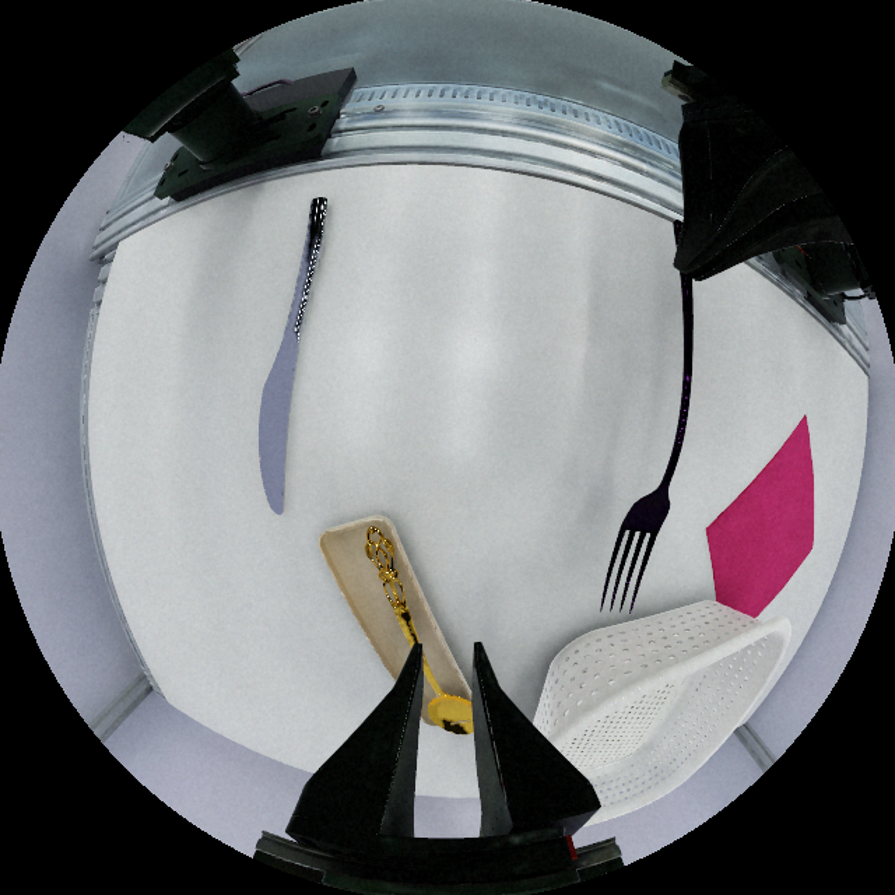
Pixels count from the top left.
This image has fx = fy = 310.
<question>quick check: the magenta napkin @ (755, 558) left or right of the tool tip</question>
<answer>Right.</answer>
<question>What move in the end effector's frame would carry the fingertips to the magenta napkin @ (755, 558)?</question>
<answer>Right by 304 mm / down by 24 mm / forward by 79 mm.</answer>
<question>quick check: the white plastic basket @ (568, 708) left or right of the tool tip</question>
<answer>Right.</answer>
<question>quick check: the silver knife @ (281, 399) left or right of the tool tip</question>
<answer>Left.</answer>
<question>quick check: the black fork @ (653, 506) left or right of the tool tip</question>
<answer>Right.</answer>
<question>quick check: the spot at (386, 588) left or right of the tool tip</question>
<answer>Left.</answer>
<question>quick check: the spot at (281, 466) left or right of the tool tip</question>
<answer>Left.</answer>
